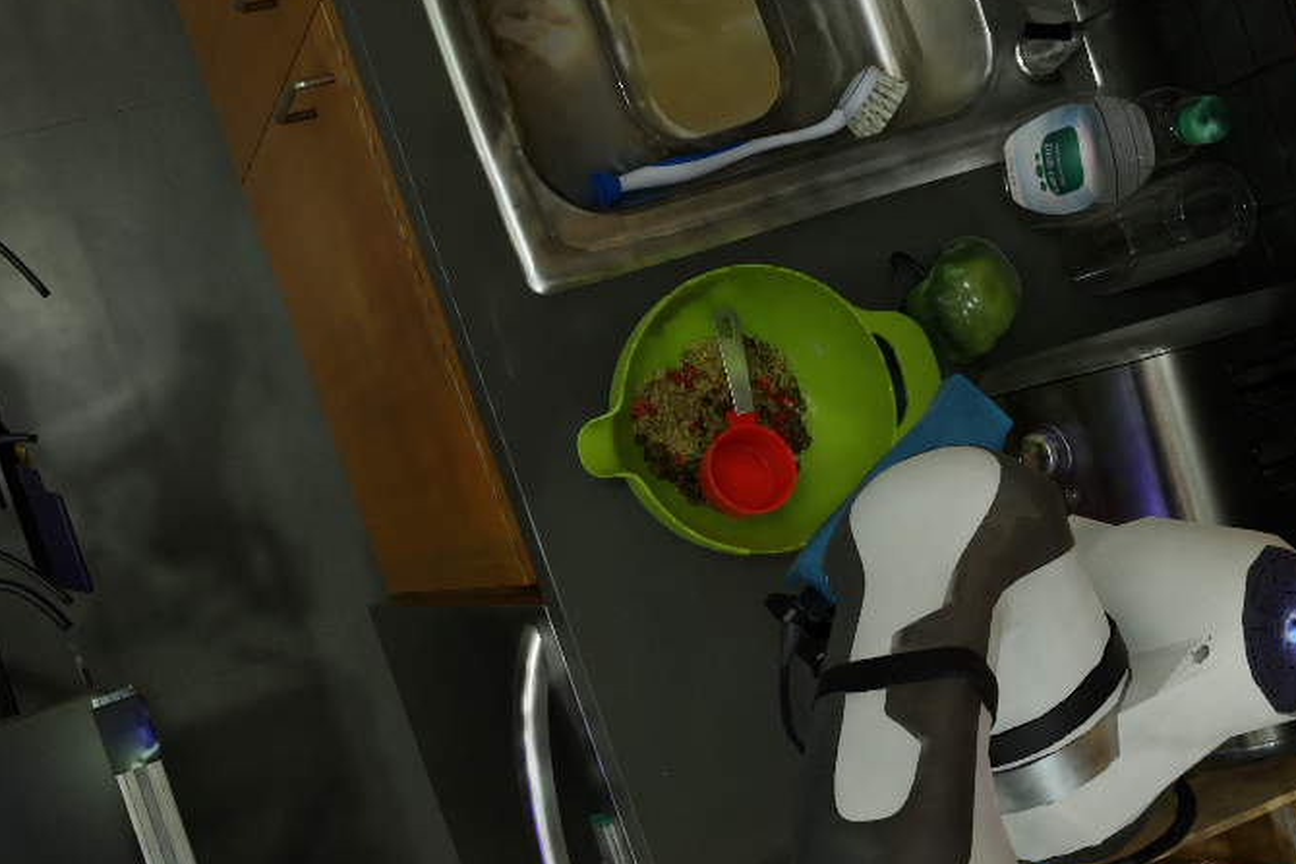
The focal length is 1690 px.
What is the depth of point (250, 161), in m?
1.65
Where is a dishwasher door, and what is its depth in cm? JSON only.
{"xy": [490, 787], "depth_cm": 148.7}
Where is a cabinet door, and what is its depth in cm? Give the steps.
Position in the image: (370, 312)
Opposite edges: (282, 93), (461, 589)
Size in pixels = sqrt((461 - 282)^2 + (589 - 93)^2) = 527 px
Actual size: about 43.6 cm
Depth = focal length * actual size / size in pixels = 1690 * 43.6 / 527 = 139.8 cm
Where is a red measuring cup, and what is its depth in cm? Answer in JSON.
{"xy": [743, 457], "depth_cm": 113.0}
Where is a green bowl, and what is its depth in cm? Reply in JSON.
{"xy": [836, 460], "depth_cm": 113.9}
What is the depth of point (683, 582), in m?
1.12
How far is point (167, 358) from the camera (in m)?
1.80
